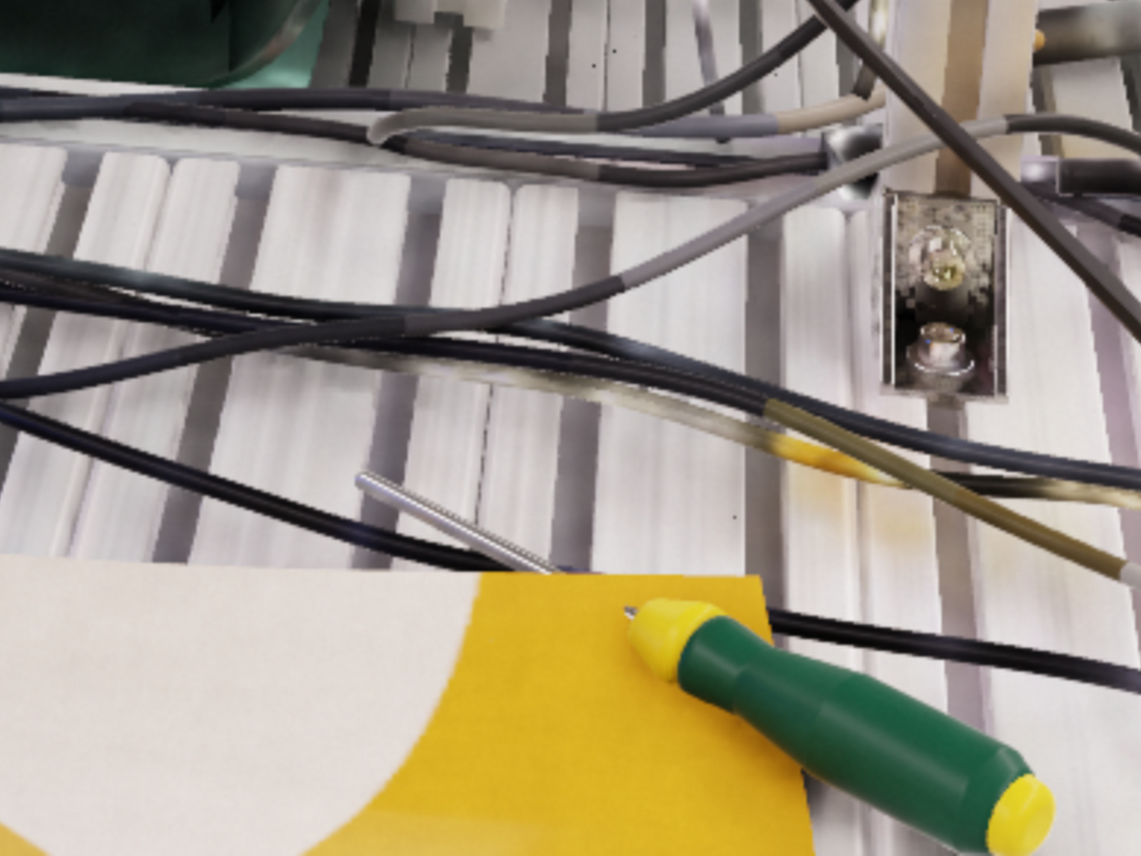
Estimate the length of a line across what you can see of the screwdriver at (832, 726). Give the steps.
Actual size ≈ 2.1 cm
Opposite edges: (809, 773), (860, 671)
Size in pixels = √((860 - 809)² + (773 - 671)²) = 114 px
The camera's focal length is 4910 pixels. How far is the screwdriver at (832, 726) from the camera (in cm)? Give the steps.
Distance = focal length · actual size / size in pixels = 4910 · 2.1 / 114 = 90.4 cm
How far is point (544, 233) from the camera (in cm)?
114.2
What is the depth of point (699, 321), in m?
1.109
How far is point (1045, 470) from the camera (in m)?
1.021
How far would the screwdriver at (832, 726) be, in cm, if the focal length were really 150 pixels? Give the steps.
Distance = focal length · actual size / size in pixels = 150 · 2.1 / 114 = 2.8 cm
